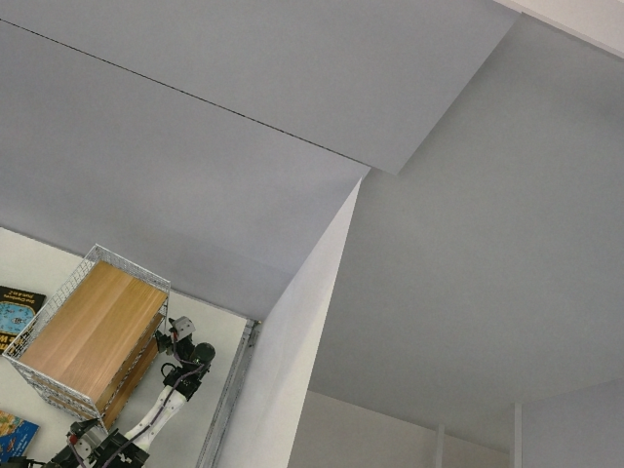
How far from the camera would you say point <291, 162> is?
I'd estimate 38.1 inches.
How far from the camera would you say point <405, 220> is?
I'd estimate 42.9 inches.
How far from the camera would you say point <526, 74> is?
I'd estimate 28.6 inches.
